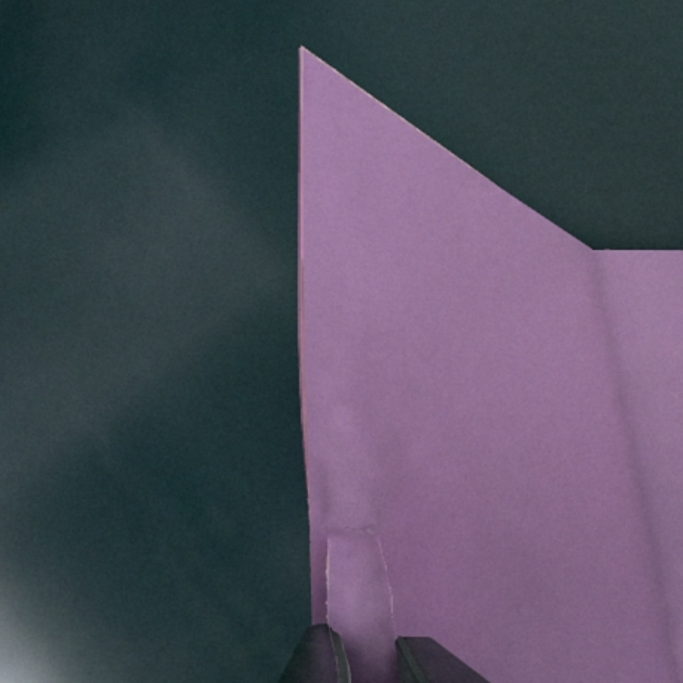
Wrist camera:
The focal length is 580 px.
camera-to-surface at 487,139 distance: 0.24 m.
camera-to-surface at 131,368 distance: 0.19 m.
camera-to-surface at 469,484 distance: 0.12 m.
